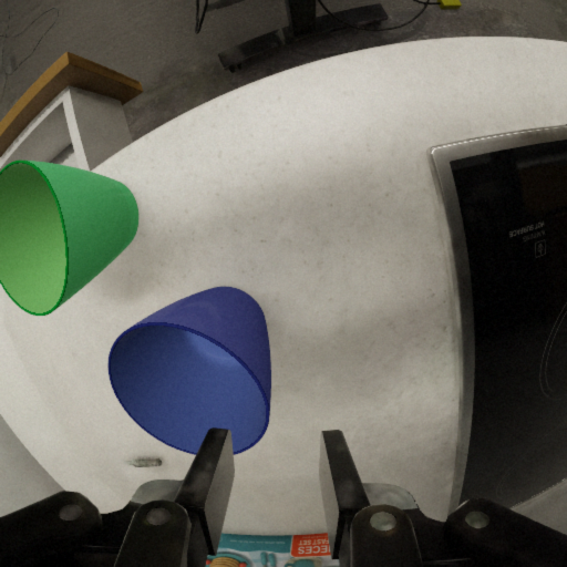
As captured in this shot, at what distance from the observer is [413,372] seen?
0.189m

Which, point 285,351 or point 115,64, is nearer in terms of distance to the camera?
point 285,351

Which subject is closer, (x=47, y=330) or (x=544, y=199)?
(x=544, y=199)

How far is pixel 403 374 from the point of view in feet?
0.626

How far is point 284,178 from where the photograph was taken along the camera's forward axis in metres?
0.157

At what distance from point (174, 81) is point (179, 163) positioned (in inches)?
42.01

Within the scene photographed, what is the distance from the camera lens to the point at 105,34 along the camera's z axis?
2.632ft

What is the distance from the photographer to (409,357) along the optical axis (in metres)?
0.186

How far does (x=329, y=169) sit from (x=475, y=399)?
20.3 centimetres

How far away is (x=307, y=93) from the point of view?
139 mm

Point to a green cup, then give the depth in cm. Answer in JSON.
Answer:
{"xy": [85, 209], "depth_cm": 10.8}

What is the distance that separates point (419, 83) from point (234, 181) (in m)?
0.124

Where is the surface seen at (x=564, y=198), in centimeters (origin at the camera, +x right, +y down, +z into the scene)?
(19.2, -5.8, 12.9)

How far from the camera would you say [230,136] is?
0.496 ft

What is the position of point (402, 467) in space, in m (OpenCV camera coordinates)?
(0.114, 0.177, 0.227)

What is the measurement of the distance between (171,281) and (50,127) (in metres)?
0.288

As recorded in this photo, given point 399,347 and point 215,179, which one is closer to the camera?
point 215,179

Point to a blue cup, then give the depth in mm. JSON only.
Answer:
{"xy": [185, 342], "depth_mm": 180}

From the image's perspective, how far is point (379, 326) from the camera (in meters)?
0.180
